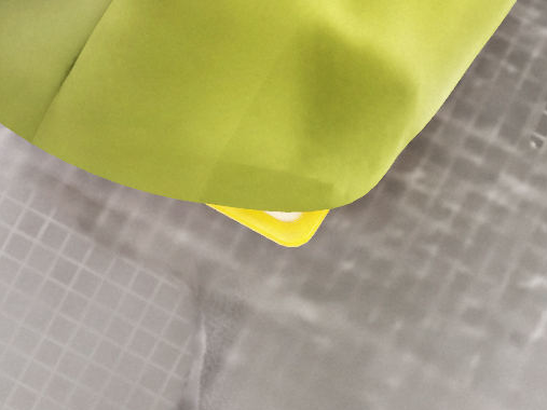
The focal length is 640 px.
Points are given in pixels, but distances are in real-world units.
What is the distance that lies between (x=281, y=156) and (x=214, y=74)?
0.028m

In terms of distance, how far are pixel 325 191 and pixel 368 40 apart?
44 mm

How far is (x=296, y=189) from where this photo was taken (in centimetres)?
18.0

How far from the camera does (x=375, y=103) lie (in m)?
0.182

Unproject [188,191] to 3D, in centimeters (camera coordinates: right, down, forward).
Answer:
(-2.4, -0.4, 17.8)

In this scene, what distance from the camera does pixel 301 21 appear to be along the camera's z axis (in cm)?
17.6

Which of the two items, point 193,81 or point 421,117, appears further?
point 421,117

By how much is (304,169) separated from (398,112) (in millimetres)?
32

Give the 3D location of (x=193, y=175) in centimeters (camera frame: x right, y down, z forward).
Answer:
(-2.2, -0.8, 17.5)

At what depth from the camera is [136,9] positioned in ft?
0.565

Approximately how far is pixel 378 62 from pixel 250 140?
4.3 cm

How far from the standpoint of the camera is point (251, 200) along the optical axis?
0.182m

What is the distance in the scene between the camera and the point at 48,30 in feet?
0.558

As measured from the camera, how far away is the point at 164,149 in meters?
0.172

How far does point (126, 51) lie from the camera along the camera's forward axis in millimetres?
170

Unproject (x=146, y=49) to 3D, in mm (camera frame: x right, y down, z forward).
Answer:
(-34, -41, 170)

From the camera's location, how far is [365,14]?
7.21 inches

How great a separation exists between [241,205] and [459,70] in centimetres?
8.1

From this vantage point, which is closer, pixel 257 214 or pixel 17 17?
pixel 17 17
